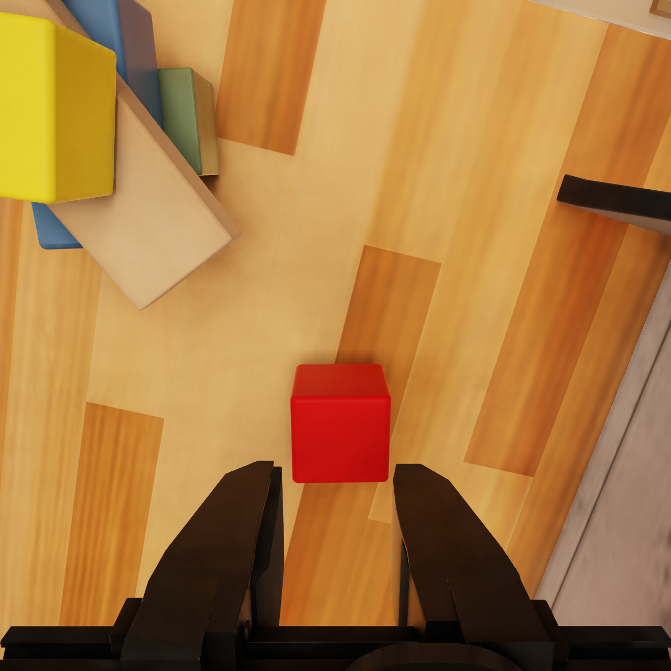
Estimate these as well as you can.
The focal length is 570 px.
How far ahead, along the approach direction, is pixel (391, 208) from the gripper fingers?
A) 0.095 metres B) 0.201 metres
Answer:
A) 0.095 metres
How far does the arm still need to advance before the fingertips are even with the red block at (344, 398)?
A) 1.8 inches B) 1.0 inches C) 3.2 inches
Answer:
A) 1.8 inches
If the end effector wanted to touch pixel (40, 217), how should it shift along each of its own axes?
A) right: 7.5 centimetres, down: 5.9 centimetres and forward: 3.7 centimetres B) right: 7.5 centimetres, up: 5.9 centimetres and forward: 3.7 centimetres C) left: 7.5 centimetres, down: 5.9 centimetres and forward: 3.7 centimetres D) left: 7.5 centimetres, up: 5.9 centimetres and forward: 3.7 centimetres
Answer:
D) left: 7.5 centimetres, up: 5.9 centimetres and forward: 3.7 centimetres
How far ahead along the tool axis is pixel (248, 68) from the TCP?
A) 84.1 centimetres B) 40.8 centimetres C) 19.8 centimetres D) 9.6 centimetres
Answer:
D) 9.6 centimetres
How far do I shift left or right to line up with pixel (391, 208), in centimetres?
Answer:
right: 1.9 centimetres
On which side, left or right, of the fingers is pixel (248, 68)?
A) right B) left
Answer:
B) left
